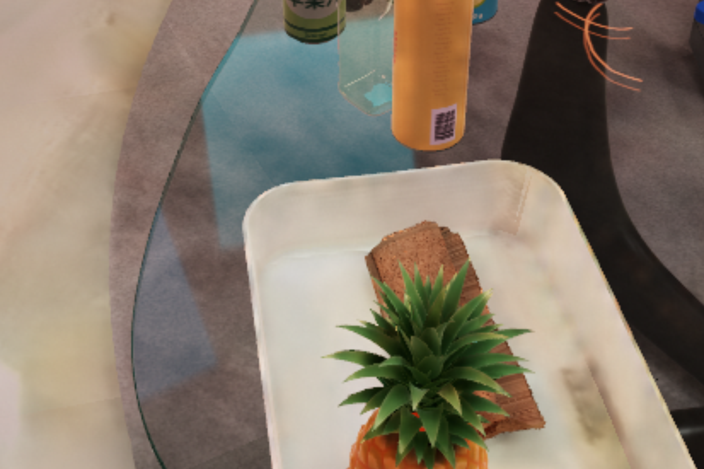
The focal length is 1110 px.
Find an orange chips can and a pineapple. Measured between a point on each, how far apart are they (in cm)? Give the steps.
Orange chips can: at (425, 28), depth ~ 95.0 cm
Pineapple: at (437, 437), depth ~ 61.5 cm
Difference across the image ~ 25.6 cm
Depth difference = 95.0 - 61.5 = 33.5 cm
Distance = sqrt(difference across the image**2 + depth difference**2) = sqrt(25.6**2 + 33.5**2) = 42.2 cm
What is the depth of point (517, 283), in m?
0.893
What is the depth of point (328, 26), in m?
1.167
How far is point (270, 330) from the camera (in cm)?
87.8
